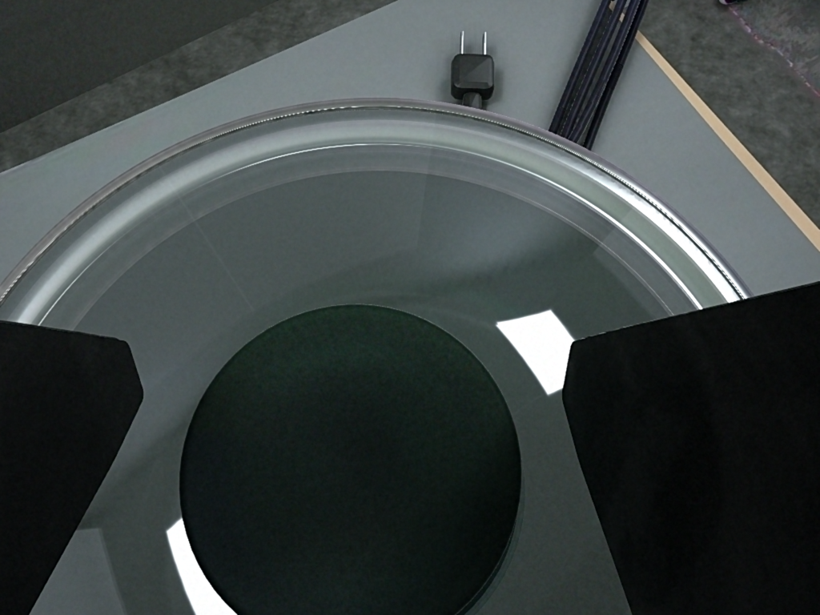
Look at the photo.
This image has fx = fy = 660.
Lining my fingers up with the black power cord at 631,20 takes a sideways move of 0.13 m right.
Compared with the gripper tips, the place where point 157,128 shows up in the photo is higher.
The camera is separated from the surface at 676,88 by 0.37 m.
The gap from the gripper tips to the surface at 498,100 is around 0.30 m.
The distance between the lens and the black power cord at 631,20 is 0.36 m.
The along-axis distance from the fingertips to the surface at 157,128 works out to 0.27 m.
